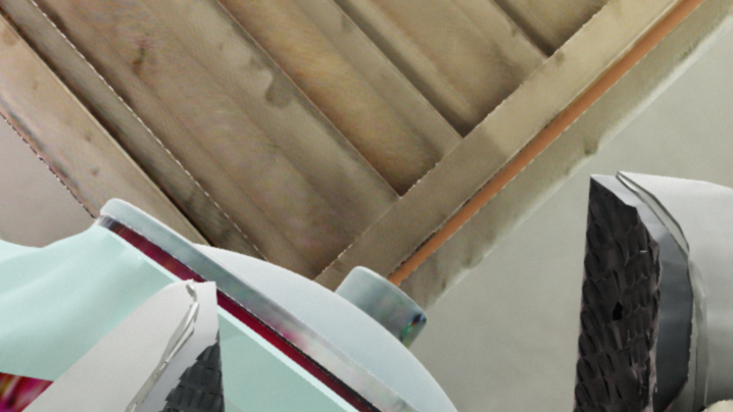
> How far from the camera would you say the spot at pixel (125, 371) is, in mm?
I'd say 107 millimeters.
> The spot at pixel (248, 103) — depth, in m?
0.547 meters.
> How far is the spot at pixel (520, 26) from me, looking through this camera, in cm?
Maybe 56.0 centimeters.
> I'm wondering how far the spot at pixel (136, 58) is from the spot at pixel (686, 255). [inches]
I get 19.8 inches.
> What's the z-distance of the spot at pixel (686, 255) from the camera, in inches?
Close to 3.5 inches.
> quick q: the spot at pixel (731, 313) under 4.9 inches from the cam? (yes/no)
yes
